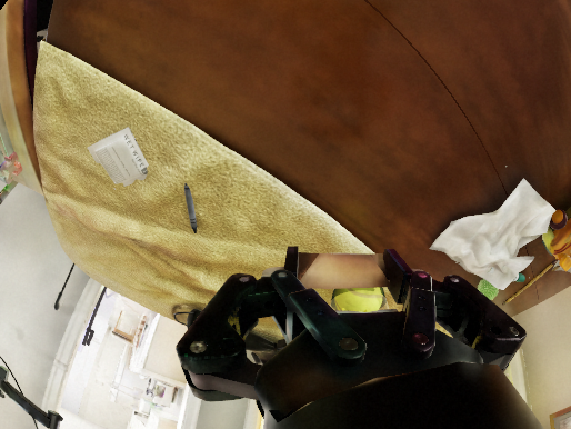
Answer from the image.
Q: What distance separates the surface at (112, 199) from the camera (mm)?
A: 280mm
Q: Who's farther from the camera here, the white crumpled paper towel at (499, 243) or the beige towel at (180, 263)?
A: The beige towel
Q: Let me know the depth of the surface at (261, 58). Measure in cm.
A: 15.9cm
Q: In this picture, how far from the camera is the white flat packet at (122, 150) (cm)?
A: 22.0cm
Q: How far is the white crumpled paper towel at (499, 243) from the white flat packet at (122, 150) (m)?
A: 0.451m
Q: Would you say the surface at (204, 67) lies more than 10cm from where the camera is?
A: Yes
